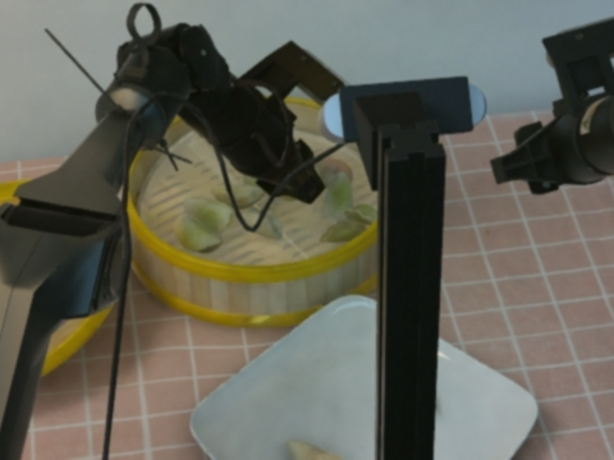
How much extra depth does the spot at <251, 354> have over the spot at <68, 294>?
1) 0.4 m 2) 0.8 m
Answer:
1)
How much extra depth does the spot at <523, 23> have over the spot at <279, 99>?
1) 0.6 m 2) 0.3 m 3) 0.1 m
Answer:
2)
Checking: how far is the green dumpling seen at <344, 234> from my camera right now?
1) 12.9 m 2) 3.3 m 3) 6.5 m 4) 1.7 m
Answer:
4)
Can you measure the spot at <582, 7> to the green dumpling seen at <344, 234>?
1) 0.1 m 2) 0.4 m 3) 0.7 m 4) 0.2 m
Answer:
2)
